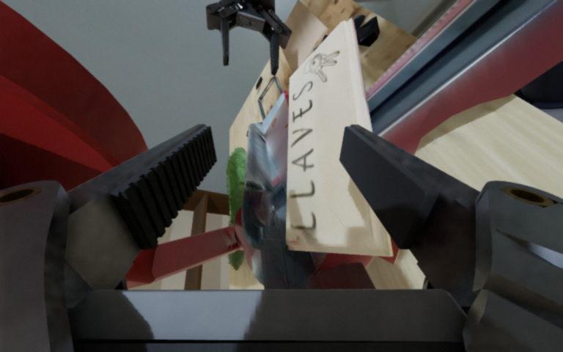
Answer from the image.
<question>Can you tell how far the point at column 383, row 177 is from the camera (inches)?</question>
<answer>The camera is 2.4 in from the point at column 383, row 177.</answer>
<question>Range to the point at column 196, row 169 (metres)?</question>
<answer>I'd say 0.081 m.</answer>
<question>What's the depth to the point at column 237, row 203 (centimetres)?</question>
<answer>I'd estimate 54.0 cm.</answer>
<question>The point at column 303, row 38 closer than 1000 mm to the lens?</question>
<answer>yes</answer>
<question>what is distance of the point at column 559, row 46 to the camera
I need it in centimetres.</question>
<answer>Close to 13.2 cm.</answer>
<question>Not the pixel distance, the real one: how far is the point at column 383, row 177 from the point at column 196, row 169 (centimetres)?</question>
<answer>I get 7.4 cm.</answer>
